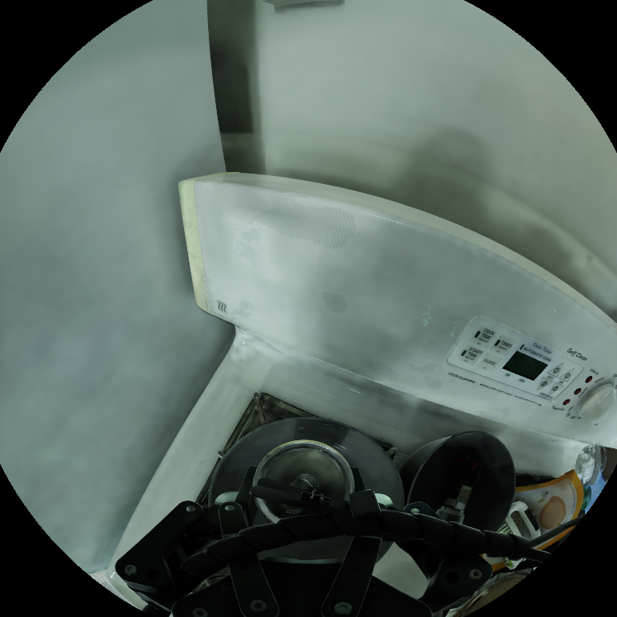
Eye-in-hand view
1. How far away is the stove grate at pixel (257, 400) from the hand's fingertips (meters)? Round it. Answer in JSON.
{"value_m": 0.17}
